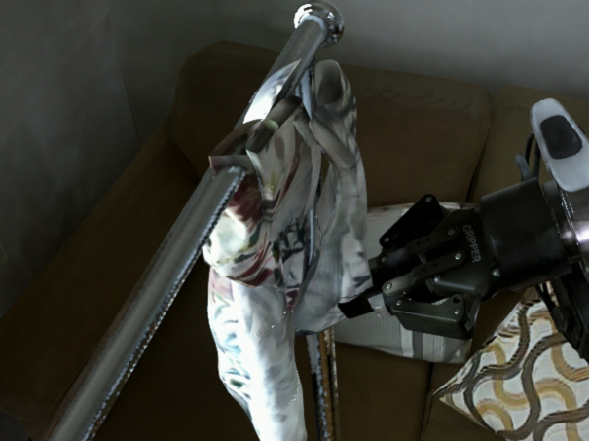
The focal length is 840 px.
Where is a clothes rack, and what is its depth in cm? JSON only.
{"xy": [191, 238], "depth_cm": 42.9}
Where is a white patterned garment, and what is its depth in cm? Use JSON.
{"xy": [276, 226], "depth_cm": 53.4}
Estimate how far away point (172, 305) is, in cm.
196.5
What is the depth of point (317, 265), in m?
0.612
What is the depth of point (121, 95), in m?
2.418
